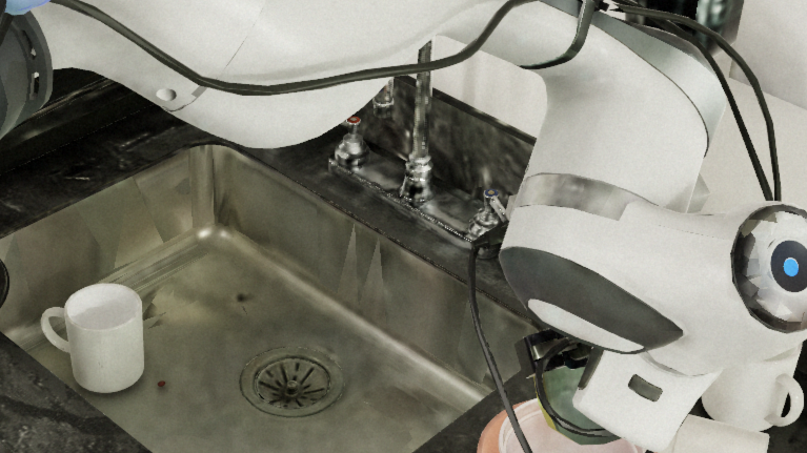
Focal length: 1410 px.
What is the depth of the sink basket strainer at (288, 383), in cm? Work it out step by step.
Actual span ≈ 8.1 cm
Edges: (255, 383), (329, 383)
Span in pixels = 329 - 255 = 74 px
Depth = focal length * actual span / span in pixels = 1410 * 8.1 / 74 = 154.3 cm
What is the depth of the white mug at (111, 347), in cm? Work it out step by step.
Actual span ≈ 11.6 cm
Edges: (77, 291), (133, 383)
Span in pixels = sqrt((133 - 77)^2 + (383 - 291)^2) = 108 px
Depth = focal length * actual span / span in pixels = 1410 * 11.6 / 108 = 151.4 cm
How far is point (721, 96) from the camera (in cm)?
81.5
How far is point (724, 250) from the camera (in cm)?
74.4
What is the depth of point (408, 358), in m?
1.560
